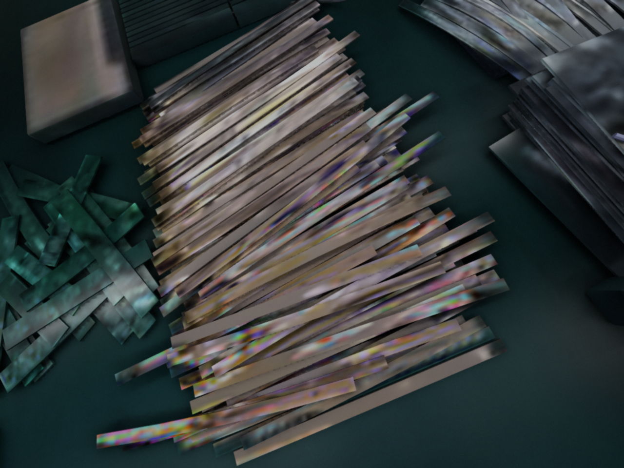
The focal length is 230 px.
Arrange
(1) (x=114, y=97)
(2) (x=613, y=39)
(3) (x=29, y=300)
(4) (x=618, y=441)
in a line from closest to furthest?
(4) (x=618, y=441) < (2) (x=613, y=39) < (3) (x=29, y=300) < (1) (x=114, y=97)

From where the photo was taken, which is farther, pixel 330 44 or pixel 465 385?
pixel 330 44

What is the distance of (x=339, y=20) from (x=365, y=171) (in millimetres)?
224

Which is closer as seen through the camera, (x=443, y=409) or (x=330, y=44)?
(x=443, y=409)

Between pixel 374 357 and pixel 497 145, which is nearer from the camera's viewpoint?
pixel 374 357

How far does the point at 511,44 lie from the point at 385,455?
1.257 ft

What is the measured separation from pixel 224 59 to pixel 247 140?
0.380 feet

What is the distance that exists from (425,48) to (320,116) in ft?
0.510

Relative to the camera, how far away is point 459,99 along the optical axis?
0.242 meters

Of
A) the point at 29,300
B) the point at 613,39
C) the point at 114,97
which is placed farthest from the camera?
the point at 114,97

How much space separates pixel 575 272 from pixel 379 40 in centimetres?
30.8

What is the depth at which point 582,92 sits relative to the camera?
0.566 ft

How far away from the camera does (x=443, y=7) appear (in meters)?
0.255

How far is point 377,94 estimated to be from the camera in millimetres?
254

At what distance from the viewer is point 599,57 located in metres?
0.179

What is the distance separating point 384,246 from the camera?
199 mm

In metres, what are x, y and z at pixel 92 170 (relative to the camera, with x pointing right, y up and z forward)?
(-0.244, 0.071, 0.255)

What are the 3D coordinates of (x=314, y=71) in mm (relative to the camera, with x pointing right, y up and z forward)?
(3, 174, 247)

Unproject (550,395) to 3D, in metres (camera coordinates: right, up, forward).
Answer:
(0.178, -0.121, 0.171)

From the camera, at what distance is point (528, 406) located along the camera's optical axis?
0.561 ft

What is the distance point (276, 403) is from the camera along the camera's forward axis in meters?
0.179

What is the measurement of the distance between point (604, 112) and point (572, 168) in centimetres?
4.2

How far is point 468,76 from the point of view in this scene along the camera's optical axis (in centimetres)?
24.8
